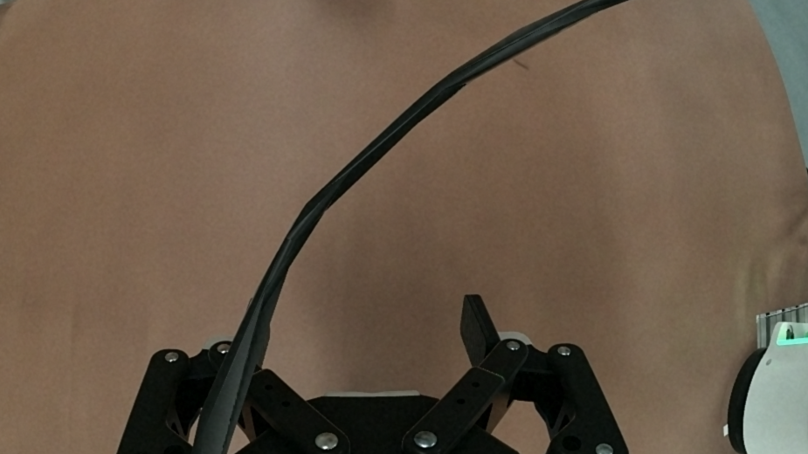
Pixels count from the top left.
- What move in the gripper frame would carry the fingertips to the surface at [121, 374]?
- 8 inches to the left, 5 inches down, 3 inches forward.
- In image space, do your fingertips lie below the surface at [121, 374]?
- No.
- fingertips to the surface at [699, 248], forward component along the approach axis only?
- 6 inches.
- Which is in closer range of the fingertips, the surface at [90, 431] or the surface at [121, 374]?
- The surface at [121, 374].
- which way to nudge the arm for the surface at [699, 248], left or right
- Right.
